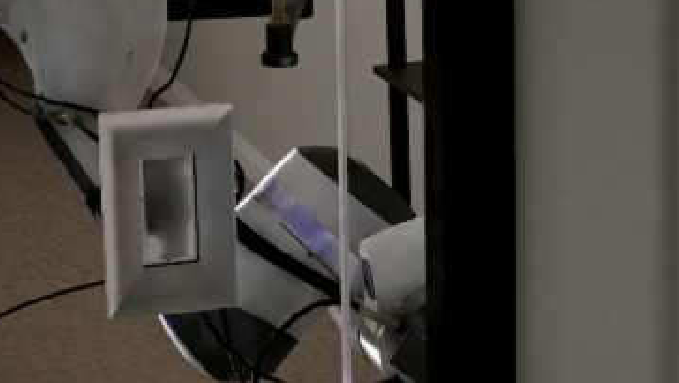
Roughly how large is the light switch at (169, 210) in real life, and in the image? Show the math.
Physical size ~ 12.4 cm
Edge pixels: (164, 107), (174, 313)
Size in pixels = sqrt((174 - 164)**2 + (313 - 107)**2) = 206 px
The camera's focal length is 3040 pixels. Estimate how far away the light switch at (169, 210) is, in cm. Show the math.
Distance from the camera = focal length * physical size / size in pixels = 3040 * 12.4 / 206 = 183.0 cm
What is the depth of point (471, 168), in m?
1.775
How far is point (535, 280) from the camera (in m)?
1.832
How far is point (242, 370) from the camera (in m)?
2.111
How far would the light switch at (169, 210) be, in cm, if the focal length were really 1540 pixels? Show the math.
Distance from the camera = focal length * physical size / size in pixels = 1540 * 12.4 / 206 = 92.7 cm
